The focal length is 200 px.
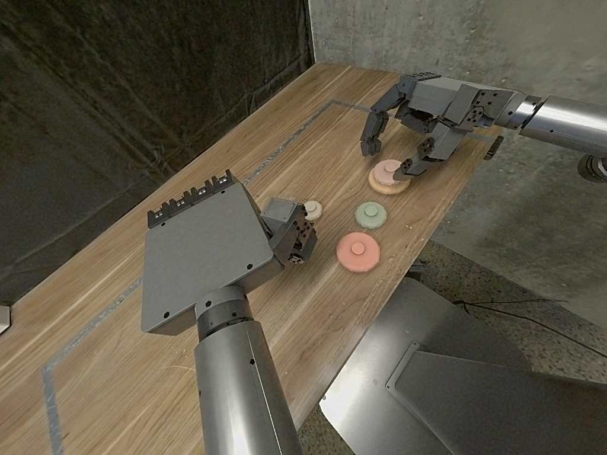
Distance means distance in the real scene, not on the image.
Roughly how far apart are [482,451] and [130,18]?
0.95 metres

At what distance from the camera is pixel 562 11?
0.42 meters

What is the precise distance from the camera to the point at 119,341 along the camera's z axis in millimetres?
419

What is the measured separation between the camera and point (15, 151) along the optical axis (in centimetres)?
41.1

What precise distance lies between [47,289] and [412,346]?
1.09m

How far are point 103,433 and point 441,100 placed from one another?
30.78 inches

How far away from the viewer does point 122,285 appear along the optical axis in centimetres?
49.0

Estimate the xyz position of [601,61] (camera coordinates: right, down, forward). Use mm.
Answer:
(659, -366, 433)

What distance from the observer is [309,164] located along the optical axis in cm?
56.1

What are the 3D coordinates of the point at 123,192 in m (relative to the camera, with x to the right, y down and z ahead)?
(-0.542, -0.106, 0.589)

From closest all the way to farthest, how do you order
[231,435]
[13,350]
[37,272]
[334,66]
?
[231,435], [13,350], [37,272], [334,66]

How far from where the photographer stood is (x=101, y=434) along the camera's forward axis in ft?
1.12

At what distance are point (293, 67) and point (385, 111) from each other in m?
0.63

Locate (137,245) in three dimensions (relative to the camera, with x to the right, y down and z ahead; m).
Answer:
(-0.461, 0.050, 0.546)

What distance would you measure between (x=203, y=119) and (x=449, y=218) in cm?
120.1

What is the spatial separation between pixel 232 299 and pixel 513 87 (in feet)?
2.87

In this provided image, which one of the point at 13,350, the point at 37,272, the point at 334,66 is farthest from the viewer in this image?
the point at 334,66

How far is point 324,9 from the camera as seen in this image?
0.72m

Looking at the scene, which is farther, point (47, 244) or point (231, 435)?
point (47, 244)

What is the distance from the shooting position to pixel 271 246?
16.0 centimetres

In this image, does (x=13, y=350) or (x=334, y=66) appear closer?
(x=13, y=350)

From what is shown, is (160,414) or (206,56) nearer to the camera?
(160,414)

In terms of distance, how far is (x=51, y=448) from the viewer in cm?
34.8
